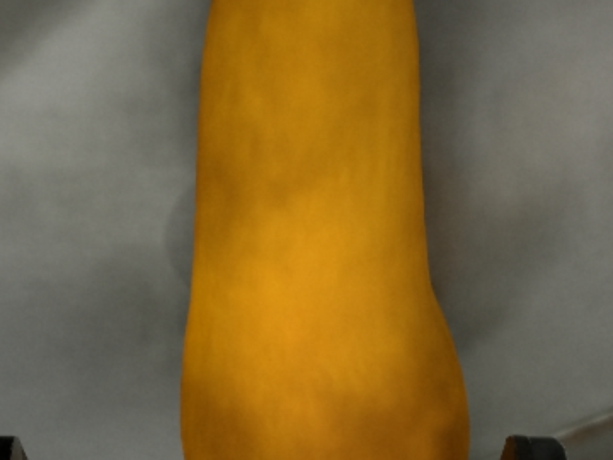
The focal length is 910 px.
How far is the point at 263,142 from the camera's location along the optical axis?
0.309 ft

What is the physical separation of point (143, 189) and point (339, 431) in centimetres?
4.7

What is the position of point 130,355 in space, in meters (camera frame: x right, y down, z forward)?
(-0.032, 0.023, 0.165)

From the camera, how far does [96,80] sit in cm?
12.1

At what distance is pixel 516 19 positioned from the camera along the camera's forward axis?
0.11 m

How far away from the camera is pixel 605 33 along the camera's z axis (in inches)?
4.48

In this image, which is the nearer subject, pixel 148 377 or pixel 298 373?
pixel 298 373

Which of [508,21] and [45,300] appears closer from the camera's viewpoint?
[508,21]

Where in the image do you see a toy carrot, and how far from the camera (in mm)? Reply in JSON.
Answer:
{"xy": [307, 316], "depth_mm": 104}

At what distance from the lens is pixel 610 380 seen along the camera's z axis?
16.7cm

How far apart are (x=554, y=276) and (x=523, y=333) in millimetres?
15

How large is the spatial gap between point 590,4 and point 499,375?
3.05 inches

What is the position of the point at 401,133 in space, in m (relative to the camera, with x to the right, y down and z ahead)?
(0.010, -0.010, 0.097)

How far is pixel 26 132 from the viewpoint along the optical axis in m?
0.13

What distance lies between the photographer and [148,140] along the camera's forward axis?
128 mm

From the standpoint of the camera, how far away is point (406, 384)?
0.375ft

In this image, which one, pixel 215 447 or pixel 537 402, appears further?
pixel 537 402

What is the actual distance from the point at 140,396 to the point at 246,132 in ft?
0.31
